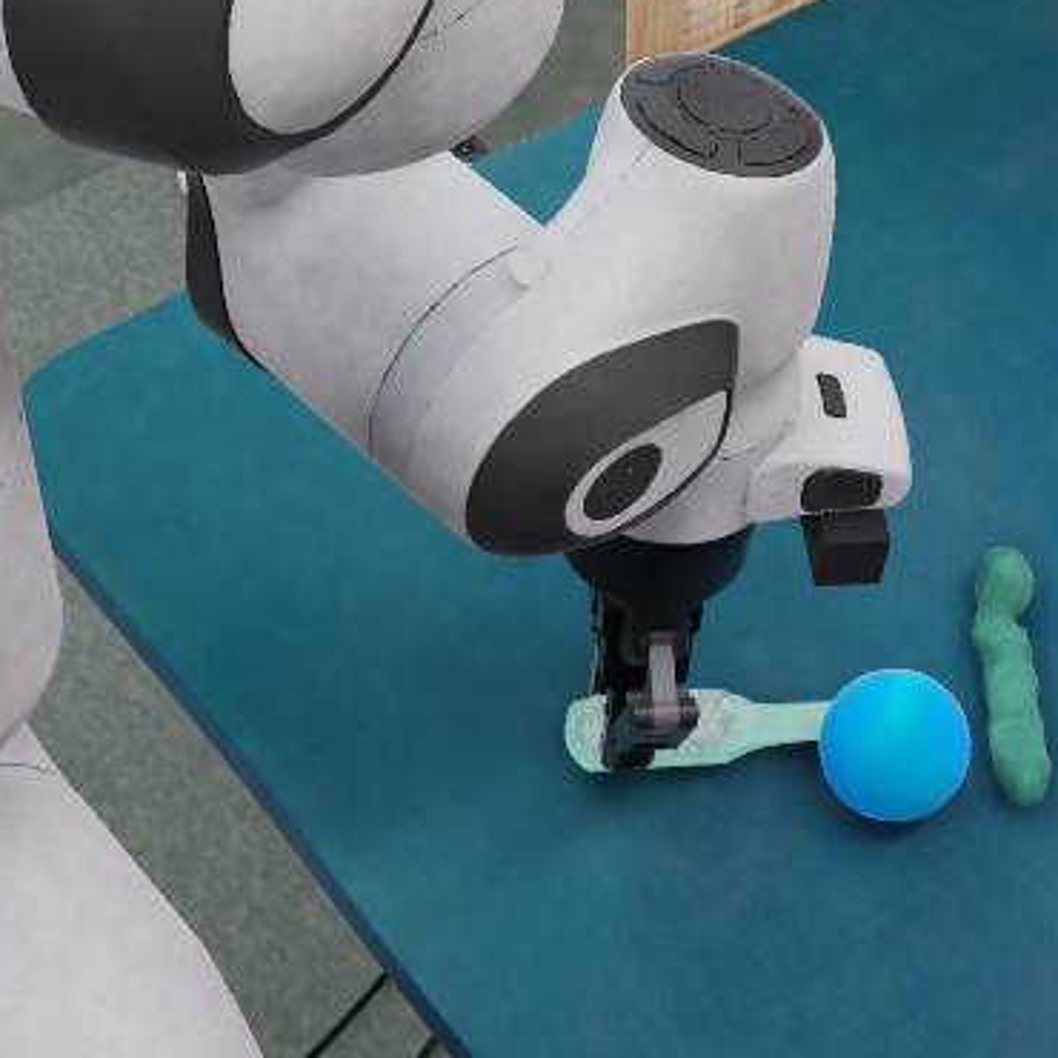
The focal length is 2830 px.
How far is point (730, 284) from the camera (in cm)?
92.1
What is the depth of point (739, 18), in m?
1.51
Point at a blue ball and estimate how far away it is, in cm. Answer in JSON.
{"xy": [913, 744], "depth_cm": 113.5}
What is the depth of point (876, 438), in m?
1.04
